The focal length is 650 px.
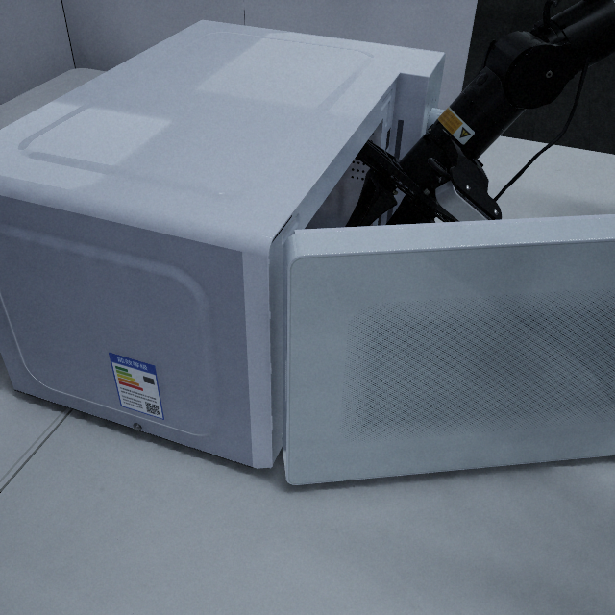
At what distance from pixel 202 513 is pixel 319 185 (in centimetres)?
29.4

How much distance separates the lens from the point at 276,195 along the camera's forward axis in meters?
0.470

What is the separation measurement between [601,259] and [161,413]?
376mm

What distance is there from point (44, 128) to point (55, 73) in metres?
0.953

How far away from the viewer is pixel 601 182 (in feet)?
3.433

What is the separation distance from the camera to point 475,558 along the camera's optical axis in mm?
528

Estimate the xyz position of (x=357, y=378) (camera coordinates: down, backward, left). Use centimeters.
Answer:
(5.3, -48.9, -3.8)

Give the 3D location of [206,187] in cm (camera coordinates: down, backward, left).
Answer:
(-8.8, -47.3, 7.4)

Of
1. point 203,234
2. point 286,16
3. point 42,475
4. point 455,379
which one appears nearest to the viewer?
point 203,234

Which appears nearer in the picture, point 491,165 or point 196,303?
point 196,303

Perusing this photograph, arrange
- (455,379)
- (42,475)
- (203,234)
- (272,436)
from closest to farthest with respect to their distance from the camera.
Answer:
(203,234), (455,379), (272,436), (42,475)

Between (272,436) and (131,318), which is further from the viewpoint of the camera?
(272,436)

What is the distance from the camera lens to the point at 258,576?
512 mm

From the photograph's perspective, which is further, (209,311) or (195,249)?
(209,311)

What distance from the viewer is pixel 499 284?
1.472ft

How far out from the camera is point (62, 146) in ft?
1.707

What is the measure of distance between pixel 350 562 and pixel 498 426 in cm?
16.7

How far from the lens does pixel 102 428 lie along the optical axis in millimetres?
625

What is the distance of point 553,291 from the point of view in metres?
0.459

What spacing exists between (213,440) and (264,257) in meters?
0.217

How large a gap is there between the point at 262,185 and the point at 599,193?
0.732m

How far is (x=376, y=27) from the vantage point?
3.760 feet

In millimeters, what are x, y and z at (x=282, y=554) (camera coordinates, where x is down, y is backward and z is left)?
(202, -527, 20)
